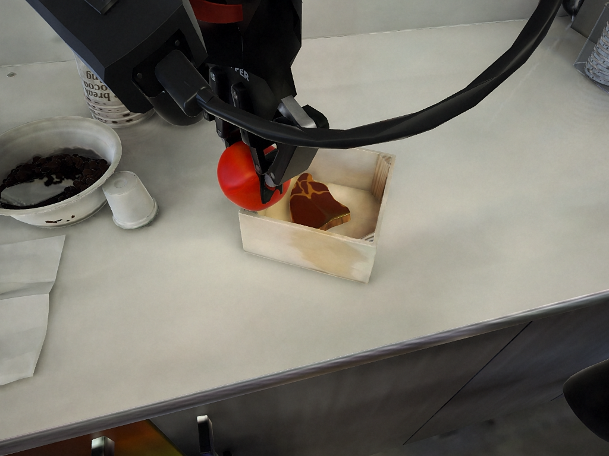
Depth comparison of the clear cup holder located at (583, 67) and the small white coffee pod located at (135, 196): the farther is the clear cup holder.
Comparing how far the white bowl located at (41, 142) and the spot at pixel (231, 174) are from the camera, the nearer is the spot at pixel (231, 174).
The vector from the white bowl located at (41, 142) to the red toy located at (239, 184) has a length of 313 mm.
